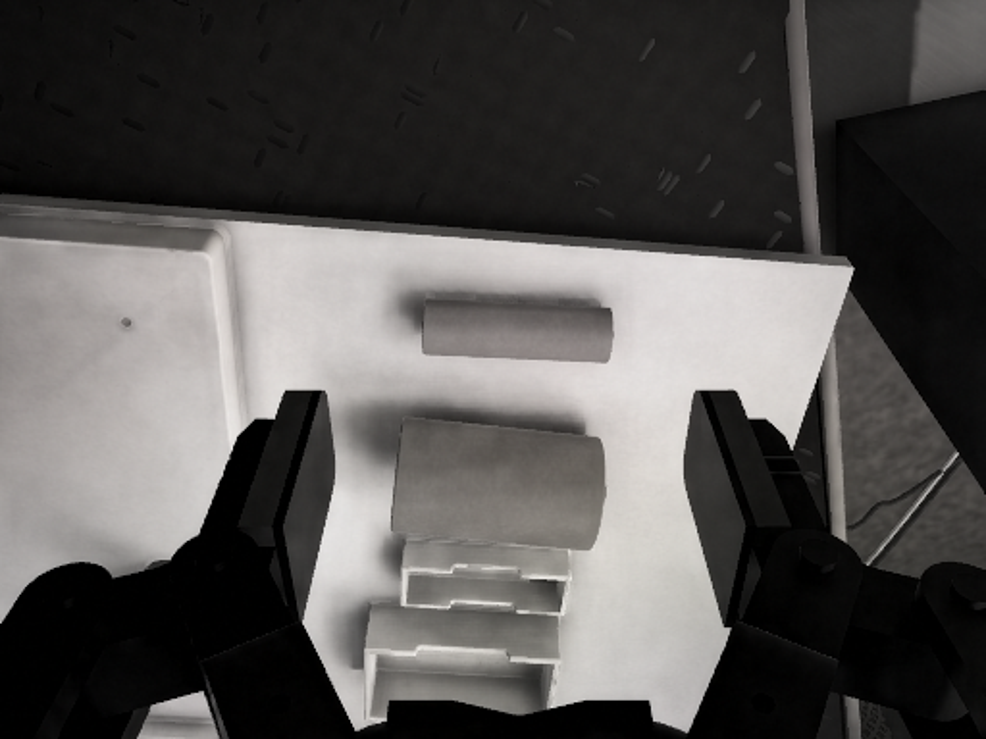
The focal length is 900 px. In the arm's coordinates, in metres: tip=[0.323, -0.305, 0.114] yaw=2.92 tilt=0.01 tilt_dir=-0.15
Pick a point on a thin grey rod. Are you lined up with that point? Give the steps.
Thin grey rod: at (567, 330)
Spot straight below the gripper: (506, 224)
Gap right in the picture ≈ 0.016 m
Gap up in the picture ≈ -0.020 m
Picture right, in the arm's axes = (cos(yaw), sin(yaw)) = (cos(2.92), sin(2.92)) = (-0.976, 0.220)
Picture up, in the arm's axes = (-sin(yaw), cos(yaw)) = (-0.220, -0.976)
Move = gap right × picture right + gap up × picture up = 0.016 × (-0.976, 0.220) + (-0.020) × (-0.220, -0.976) = (-0.011, 0.023) m
Target = tip + move = (0.323, -0.305) + (-0.011, 0.023) = (0.312, -0.282) m
Length of the move = √((-0.011)² + 0.023²) = 0.025 m
Lined up (within 0.02 m)? 0.025 ≥ 0.02, so no
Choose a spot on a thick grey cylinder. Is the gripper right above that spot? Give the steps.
Thick grey cylinder: at (453, 470)
Spot straight below the gripper: (506, 224)
Gap right in the picture ≈ -0.014 m
Gap up in the picture ≈ -0.056 m
Picture right, in the arm's axes = (cos(yaw), sin(yaw)) = (cos(2.92), sin(2.92)) = (-0.976, 0.220)
Picture up, in the arm's axes = (-sin(yaw), cos(yaw)) = (-0.220, -0.976)
Move = gap right × picture right + gap up × picture up = -0.014 × (-0.976, 0.220) + (-0.056) × (-0.220, -0.976) = (0.026, 0.052) m
Target = tip + move = (0.323, -0.305) + (0.026, 0.052) = (0.349, -0.253) m
Length of the move = √(0.026² + 0.052²) = 0.058 m
Lined up (within 0.02 m)? 0.058 ≥ 0.02, so no
